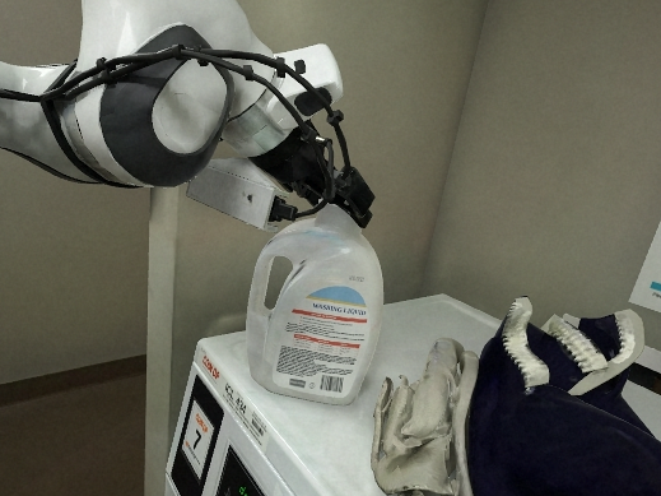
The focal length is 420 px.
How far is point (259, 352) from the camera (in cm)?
59.3
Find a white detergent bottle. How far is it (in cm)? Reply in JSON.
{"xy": [296, 348], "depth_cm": 55.5}
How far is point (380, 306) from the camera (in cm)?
55.2
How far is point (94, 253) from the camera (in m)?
2.034
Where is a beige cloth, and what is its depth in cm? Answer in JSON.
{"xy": [436, 430], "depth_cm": 49.0}
